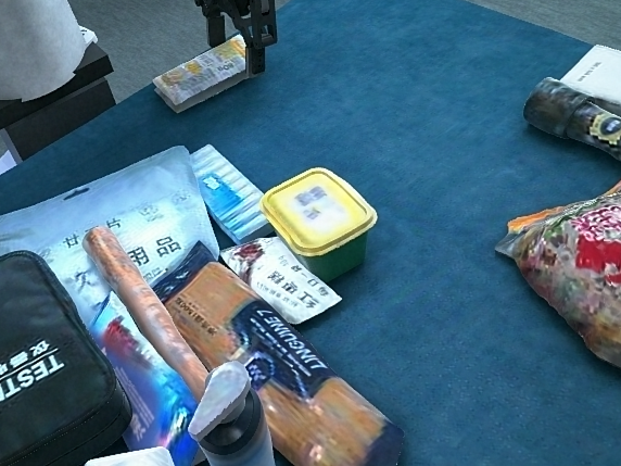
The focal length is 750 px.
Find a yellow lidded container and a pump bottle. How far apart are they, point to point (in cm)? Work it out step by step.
Yellow lidded container: at (338, 219), depth ~ 62.6 cm
Pump bottle: at (239, 411), depth ~ 44.5 cm
Difference in the image plane ~ 14.1 cm
Depth difference = 62.6 - 44.5 = 18.1 cm
Distance = sqrt(difference in the image plane**2 + depth difference**2) = sqrt(14.1**2 + 18.1**2) = 22.9 cm
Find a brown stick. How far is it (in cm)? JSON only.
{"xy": [138, 300], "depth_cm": 63.3}
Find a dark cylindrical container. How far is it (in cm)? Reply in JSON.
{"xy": [600, 123], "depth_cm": 67.4}
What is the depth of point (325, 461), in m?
0.523
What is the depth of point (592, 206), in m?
0.594
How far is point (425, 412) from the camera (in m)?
0.552
